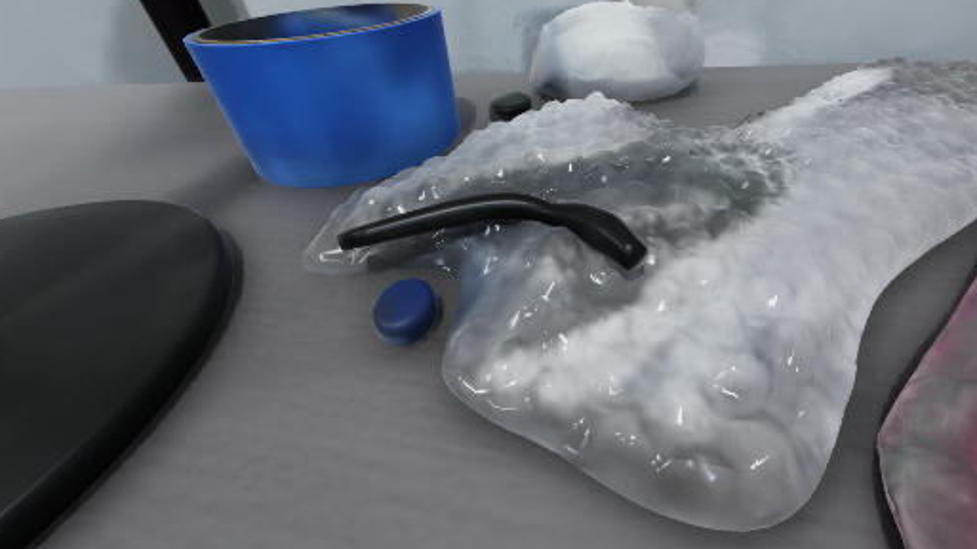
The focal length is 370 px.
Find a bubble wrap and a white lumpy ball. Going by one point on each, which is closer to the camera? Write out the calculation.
Bubble wrap: at (549, 332), depth: about 6.0 cm
White lumpy ball: at (593, 60), depth: about 15.5 cm
Compare the depths: 6.0 < 15.5
Closer: bubble wrap
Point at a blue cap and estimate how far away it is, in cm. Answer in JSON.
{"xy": [402, 313], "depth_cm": 6.9}
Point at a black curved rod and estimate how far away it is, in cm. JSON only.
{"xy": [602, 241], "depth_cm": 6.9}
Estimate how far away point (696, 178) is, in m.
0.09
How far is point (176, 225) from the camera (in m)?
0.10
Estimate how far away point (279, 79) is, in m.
0.10
